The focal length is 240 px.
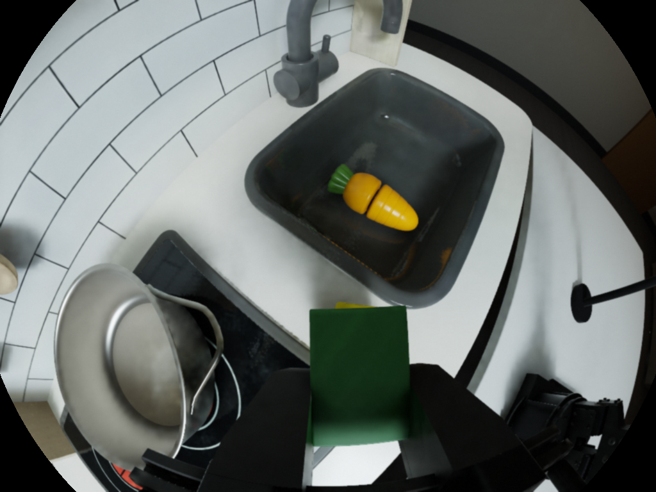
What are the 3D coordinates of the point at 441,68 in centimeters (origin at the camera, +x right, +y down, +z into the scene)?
(16.3, -25.6, 25.6)

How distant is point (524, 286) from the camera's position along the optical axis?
0.878ft

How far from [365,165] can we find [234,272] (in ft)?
0.606

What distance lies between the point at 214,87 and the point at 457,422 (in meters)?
0.237

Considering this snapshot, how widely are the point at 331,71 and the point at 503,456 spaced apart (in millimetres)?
275

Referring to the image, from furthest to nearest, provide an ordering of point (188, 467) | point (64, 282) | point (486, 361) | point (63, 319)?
point (486, 361) > point (64, 282) > point (63, 319) > point (188, 467)

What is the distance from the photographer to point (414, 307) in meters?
0.144

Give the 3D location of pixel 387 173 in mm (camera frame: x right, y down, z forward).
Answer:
(66, -81, 258)

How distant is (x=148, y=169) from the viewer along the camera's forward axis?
0.490ft

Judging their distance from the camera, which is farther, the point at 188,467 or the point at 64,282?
the point at 64,282

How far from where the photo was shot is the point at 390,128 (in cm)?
28.4

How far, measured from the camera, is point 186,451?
0.105m

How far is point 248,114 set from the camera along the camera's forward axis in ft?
0.680

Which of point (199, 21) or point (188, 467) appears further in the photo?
point (199, 21)

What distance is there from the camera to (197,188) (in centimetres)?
17.8

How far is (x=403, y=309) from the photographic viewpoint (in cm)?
6.0

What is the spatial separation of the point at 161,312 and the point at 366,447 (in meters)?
0.144
